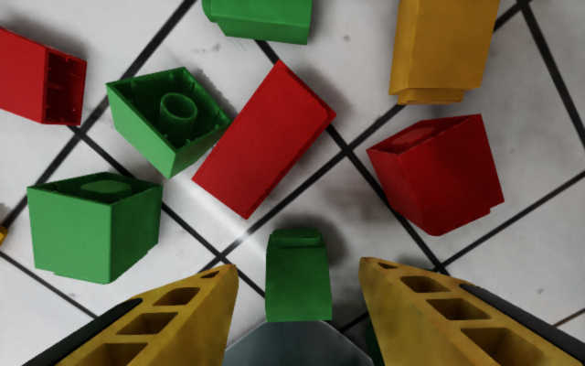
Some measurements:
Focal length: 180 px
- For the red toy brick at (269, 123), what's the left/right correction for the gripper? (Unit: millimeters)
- left by 11 mm
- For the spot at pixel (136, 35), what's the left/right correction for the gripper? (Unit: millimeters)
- left by 74 mm
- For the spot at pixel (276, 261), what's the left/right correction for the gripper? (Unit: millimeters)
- left by 10 mm
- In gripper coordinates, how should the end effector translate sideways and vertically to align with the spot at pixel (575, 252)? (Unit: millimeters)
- right by 178 mm; down by 12 mm
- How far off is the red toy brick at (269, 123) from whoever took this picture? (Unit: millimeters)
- 73 mm
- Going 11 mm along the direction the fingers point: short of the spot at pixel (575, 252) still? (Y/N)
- Y
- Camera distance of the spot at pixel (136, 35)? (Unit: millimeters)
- 86 mm
